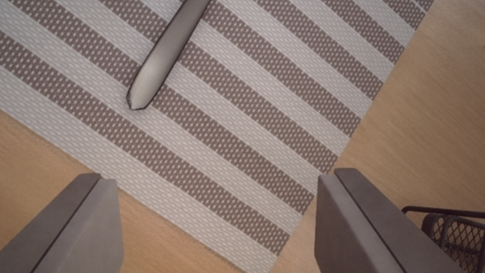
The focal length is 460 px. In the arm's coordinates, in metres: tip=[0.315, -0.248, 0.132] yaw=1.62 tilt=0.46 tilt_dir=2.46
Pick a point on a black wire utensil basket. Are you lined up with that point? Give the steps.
Black wire utensil basket: pixel (430, 226)
Spot straight below the gripper: (139, 194)
Offset right in the picture ≈ 0.123 m
Offset up in the picture ≈ -0.016 m
Picture right, in the arm's axes = (cos(yaw), sin(yaw)) = (cos(1.62), sin(1.62)) = (-0.049, 0.999)
Picture up, in the arm's axes = (-sin(yaw), cos(yaw)) = (-0.999, -0.049)
Move = offset right × picture right + offset up × picture up = 0.123 × (-0.049, 0.999) + (-0.016) × (-0.999, -0.049) = (0.010, 0.124) m
Goal = tip + move = (0.315, -0.248) + (0.010, 0.124) = (0.325, -0.124) m
Length of the move = √(0.010² + 0.124²) = 0.124 m
Lined up (within 0.02 m)? 0.124 ≥ 0.02, so no
